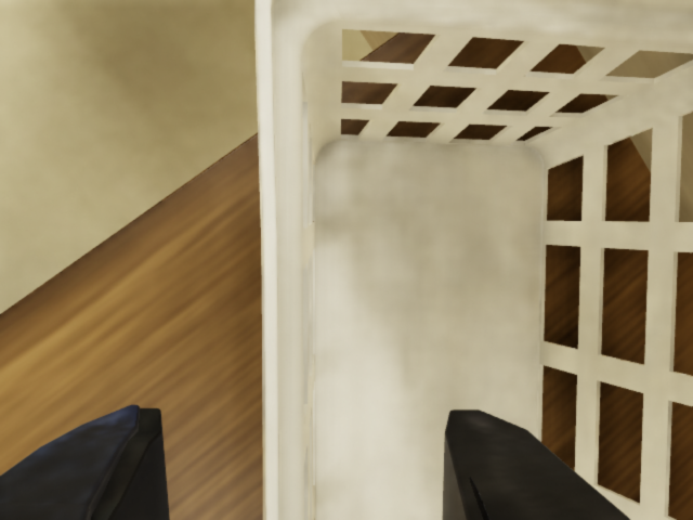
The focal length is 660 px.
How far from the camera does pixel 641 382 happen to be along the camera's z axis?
14.3 cm

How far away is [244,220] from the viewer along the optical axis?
151mm

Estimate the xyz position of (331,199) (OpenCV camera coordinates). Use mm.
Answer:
(-3, -14, 154)

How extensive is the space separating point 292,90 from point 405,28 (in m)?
0.02

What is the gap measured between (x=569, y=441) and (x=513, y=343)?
33 mm

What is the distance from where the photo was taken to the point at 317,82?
117 millimetres

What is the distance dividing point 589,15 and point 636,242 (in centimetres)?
5.5

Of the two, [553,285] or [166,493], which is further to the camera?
[553,285]

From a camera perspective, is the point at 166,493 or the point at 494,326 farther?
the point at 494,326

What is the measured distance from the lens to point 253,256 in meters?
0.15

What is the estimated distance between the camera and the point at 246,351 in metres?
0.15

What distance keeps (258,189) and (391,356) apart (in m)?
0.05

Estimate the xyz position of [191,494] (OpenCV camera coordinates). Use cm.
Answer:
(-3.6, 5.4, 15.2)

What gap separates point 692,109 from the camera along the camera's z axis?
0.430 feet

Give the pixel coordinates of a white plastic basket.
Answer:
(437, 309)

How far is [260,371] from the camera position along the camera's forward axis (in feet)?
0.51

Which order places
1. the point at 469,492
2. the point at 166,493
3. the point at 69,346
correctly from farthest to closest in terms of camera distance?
1. the point at 69,346
2. the point at 166,493
3. the point at 469,492

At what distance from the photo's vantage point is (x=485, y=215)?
0.539 ft
